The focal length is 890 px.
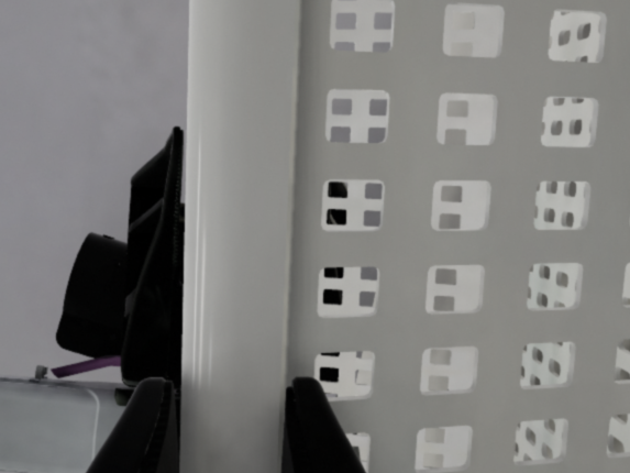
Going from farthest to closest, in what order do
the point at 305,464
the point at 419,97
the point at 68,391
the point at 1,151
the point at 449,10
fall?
the point at 1,151 > the point at 68,391 > the point at 449,10 > the point at 419,97 > the point at 305,464

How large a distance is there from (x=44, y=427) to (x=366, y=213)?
32.4 centimetres

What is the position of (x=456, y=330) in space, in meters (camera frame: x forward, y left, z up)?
(0.110, -0.017, -0.012)

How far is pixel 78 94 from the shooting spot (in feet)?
2.19

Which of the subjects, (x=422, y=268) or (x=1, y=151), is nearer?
(x=422, y=268)

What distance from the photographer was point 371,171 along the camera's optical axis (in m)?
0.10

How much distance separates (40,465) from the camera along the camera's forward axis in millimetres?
496

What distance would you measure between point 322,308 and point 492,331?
0.23 meters

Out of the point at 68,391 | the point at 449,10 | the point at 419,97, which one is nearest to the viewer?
the point at 419,97

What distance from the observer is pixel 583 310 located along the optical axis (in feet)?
0.38

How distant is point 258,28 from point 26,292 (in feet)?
2.29

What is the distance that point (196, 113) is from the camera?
0.09 metres

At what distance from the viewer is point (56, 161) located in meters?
0.69

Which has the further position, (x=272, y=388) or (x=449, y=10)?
(x=449, y=10)

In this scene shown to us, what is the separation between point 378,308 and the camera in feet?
0.35

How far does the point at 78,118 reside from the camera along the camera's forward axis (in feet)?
2.22

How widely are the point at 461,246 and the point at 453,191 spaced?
382 millimetres

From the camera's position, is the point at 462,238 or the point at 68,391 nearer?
the point at 462,238

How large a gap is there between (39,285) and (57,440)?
26.7 cm

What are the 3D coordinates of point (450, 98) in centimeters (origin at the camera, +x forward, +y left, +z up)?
(32.7, -4.8, 4.9)

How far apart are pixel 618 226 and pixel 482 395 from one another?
0.03 meters

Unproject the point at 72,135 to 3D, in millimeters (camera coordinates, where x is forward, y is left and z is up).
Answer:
(683, 188, 78)

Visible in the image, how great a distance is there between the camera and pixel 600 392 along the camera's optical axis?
11.8 cm
